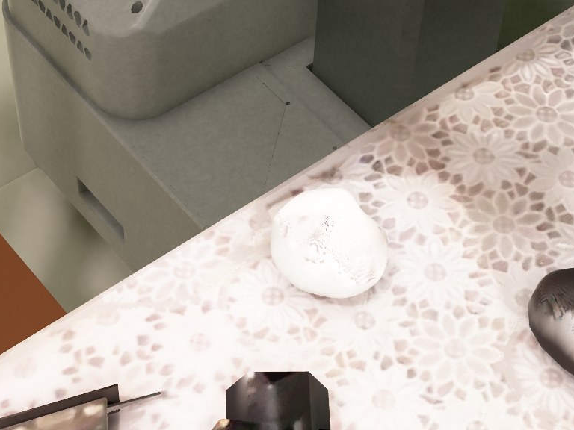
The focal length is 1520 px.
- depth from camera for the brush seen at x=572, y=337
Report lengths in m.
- 0.58m
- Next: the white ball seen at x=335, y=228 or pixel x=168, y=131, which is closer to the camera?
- The white ball seen at x=335, y=228
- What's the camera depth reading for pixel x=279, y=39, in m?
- 1.38m
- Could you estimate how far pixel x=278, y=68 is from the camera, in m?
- 1.38m
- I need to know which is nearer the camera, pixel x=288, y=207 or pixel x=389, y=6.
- Pixel x=288, y=207
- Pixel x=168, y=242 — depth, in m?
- 1.34m
